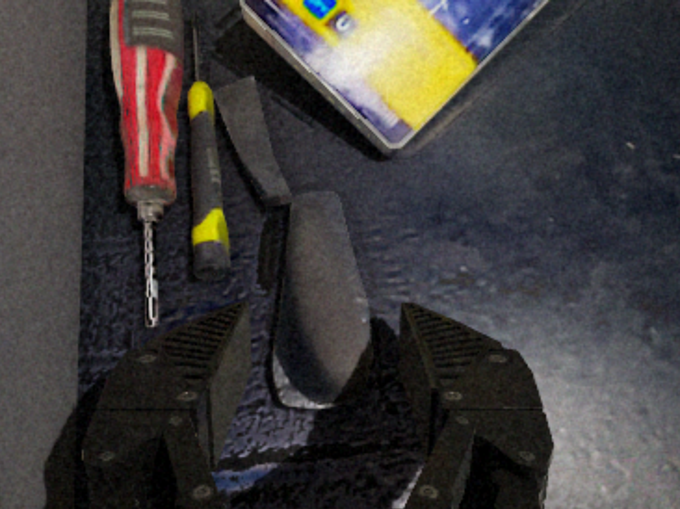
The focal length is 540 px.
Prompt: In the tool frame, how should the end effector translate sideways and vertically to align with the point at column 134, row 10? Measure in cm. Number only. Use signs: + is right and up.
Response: (-8.3, 12.4)

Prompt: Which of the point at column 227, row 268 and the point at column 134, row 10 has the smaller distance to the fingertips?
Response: point at column 227, row 268

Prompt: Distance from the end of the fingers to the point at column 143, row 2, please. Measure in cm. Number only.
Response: 16.3

